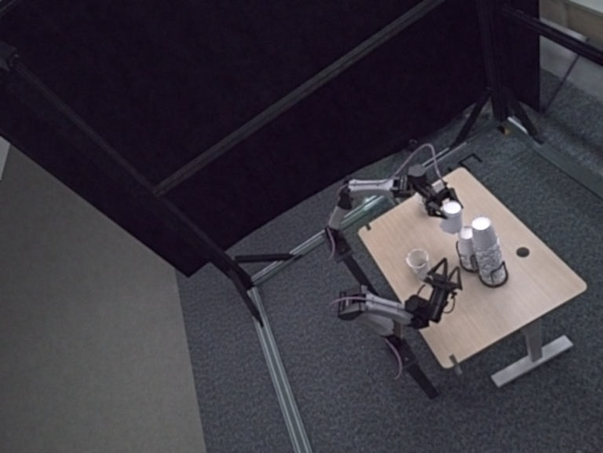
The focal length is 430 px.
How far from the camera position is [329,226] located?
204.0cm

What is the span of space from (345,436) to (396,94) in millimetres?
2196

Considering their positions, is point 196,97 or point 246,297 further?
point 246,297

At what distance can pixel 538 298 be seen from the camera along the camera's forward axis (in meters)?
1.635

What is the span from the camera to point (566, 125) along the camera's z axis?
2.854 meters

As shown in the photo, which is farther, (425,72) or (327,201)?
(327,201)

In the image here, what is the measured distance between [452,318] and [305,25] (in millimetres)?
1799

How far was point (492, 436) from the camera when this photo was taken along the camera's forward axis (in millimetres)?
2067

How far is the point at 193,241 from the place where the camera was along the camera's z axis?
2715 millimetres

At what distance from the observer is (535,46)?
2549 millimetres

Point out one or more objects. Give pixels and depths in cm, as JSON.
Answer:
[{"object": "double cup holder", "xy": [507, 274], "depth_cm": 172.3}, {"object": "white paper cup", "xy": [452, 225], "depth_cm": 158.8}]

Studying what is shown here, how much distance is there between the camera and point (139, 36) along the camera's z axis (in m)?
2.274

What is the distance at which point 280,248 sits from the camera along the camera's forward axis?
333.5cm

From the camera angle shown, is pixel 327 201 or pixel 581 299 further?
pixel 327 201

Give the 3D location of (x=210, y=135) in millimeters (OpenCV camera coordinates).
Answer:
(-598, -593, 2841)

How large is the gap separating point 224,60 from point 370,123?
1.148 metres

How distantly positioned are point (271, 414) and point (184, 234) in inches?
47.54

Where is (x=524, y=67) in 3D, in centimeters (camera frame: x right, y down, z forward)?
(141.9, -101.3, 277.0)
